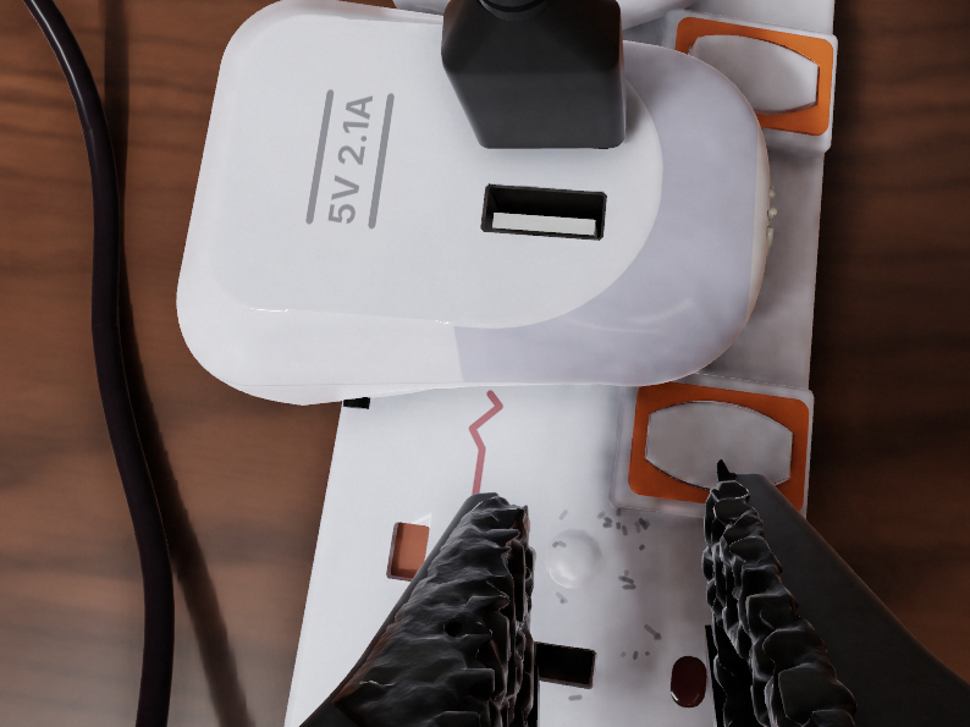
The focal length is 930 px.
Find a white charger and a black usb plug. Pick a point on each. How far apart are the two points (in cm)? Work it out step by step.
White charger: pixel (285, 263), depth ≈ 10.0 cm
Black usb plug: pixel (546, 67), depth ≈ 8.1 cm
Gap in the image plane ≈ 3.3 cm
Depth gap = 10.0 - 8.1 = 1.9 cm
Distance = √(gap in the image plane² + depth gap²) = √(3.3² + 1.9²) = 3.8 cm
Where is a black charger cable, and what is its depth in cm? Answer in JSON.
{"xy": [158, 699], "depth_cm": 13.5}
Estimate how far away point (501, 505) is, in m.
0.089
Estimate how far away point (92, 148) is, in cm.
16.4
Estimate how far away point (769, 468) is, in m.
0.122
